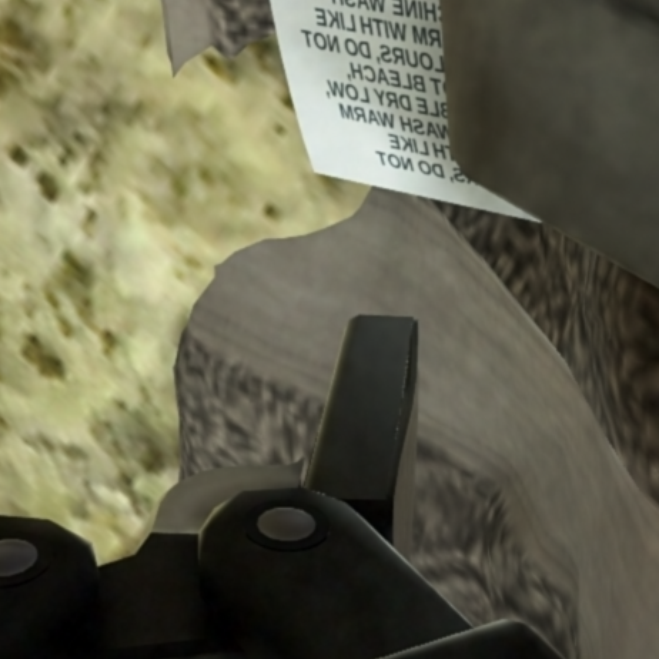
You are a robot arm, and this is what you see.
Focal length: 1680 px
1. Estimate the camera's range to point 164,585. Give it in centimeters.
12.0 cm, roughly.
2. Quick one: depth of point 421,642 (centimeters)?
About 10.4 cm from the camera.
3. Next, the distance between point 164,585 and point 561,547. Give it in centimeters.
It comes to 7.9 cm.
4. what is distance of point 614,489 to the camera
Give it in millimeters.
Close to 165 mm.
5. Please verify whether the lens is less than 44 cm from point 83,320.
yes
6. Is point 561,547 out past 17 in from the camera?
no
